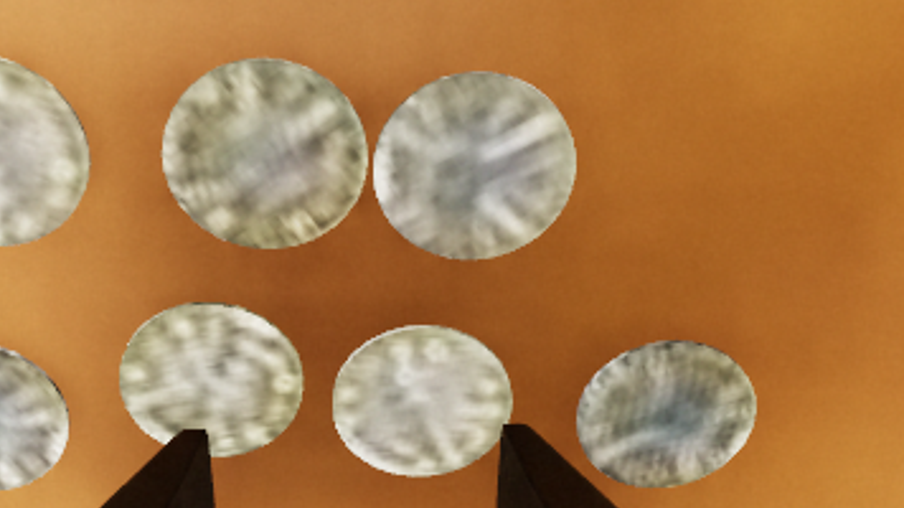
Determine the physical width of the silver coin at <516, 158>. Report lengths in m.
0.025 meters
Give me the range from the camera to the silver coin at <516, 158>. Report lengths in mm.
120 millimeters
